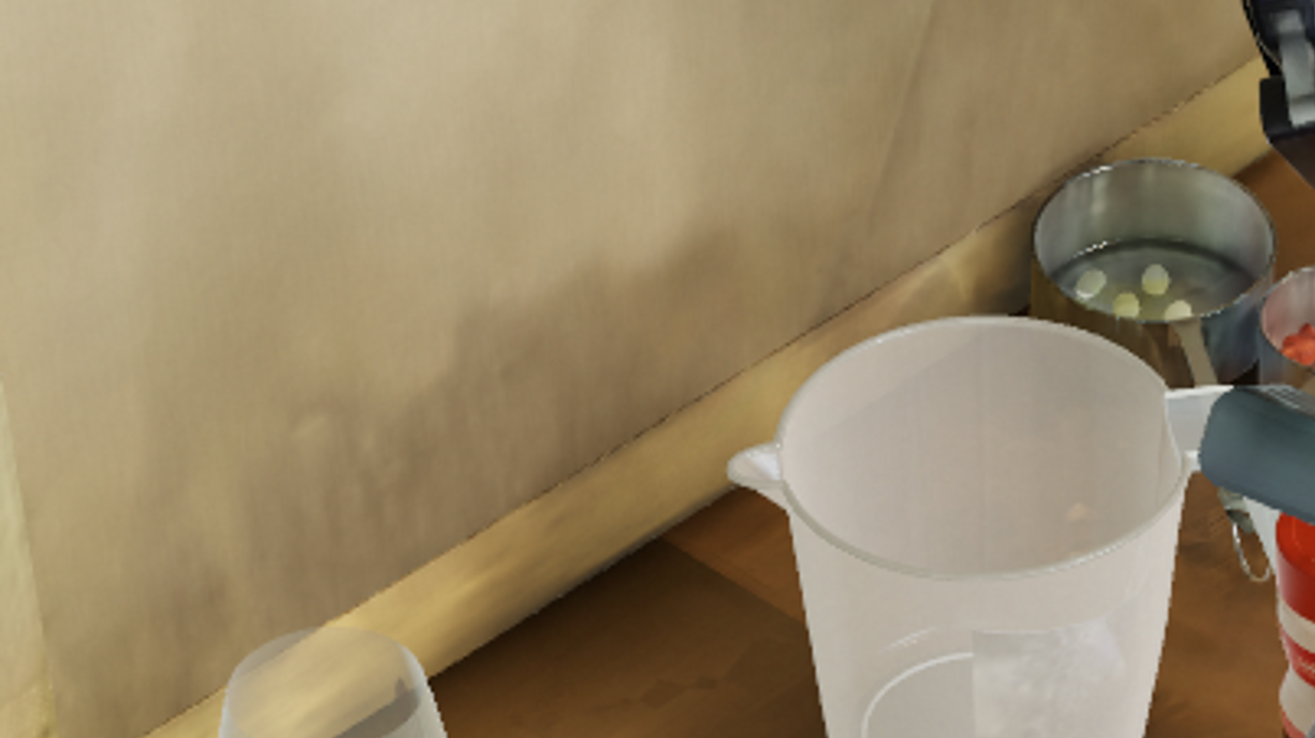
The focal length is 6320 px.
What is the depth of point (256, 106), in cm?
194.8
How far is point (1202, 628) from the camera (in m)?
2.118
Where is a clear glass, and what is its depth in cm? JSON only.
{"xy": [311, 706], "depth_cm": 199.1}
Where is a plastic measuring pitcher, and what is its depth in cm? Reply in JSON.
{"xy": [898, 481], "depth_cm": 208.0}
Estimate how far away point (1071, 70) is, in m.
2.243
